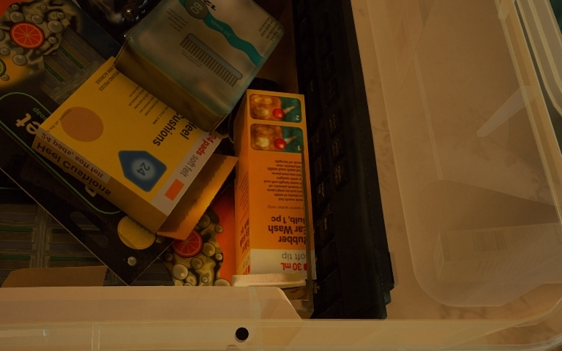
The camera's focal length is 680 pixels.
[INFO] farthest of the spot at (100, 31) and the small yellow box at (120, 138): the spot at (100, 31)
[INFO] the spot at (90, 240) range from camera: 0.398 meters
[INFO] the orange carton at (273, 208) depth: 0.421 meters
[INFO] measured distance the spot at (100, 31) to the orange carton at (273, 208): 0.181 meters
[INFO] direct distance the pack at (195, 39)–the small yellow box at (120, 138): 0.085 meters
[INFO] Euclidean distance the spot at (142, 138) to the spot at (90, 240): 0.070 meters
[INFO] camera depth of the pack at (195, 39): 0.445 meters
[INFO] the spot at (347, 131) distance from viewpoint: 0.429 meters
